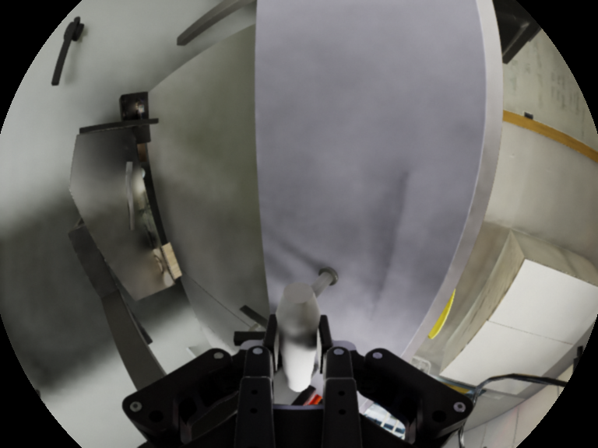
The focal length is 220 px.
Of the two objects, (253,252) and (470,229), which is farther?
(253,252)

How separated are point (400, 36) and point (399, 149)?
5.5 centimetres

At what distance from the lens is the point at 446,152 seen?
0.07m

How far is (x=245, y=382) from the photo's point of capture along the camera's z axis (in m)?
0.07

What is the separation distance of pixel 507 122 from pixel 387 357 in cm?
118.7

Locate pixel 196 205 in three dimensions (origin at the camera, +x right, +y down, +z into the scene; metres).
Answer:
(-0.228, -0.041, 0.441)

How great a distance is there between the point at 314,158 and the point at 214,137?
10.92 inches

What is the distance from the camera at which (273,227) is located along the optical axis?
0.505 ft

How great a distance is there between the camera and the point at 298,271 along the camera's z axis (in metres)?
0.16

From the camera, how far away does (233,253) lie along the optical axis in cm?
41.0

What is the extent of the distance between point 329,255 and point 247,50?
0.28 metres

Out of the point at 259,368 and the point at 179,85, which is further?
the point at 179,85

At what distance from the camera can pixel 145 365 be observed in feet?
1.04

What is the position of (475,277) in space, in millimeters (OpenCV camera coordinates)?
(1047, 317, 949)

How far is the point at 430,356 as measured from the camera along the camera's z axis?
4.375 feet

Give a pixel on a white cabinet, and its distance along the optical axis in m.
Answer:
[475, 365], 0.786 m

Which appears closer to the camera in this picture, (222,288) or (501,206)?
(222,288)

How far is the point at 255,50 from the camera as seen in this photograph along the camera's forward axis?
0.11 meters
